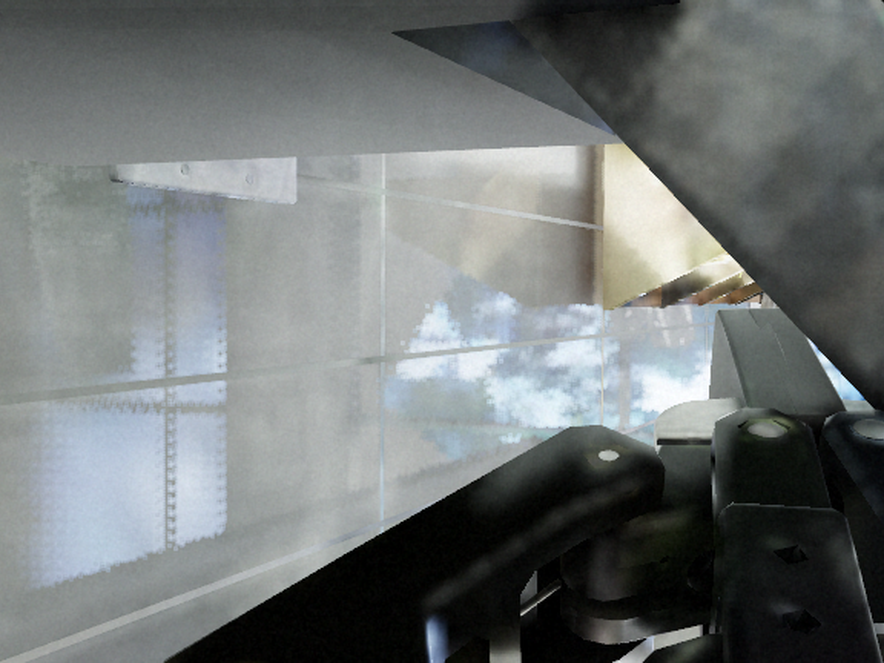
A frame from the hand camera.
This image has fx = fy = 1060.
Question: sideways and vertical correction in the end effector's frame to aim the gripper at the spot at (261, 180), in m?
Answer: 0.179 left and 0.075 down

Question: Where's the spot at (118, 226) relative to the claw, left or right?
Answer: left

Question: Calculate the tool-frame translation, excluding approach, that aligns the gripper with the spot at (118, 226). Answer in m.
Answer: 0.219 left and 0.072 down

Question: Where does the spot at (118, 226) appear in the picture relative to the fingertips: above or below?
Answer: above

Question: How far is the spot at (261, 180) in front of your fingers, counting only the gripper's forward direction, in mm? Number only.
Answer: 374

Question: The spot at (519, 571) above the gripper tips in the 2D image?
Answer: no

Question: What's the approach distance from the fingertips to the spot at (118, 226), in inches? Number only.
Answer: 11.3

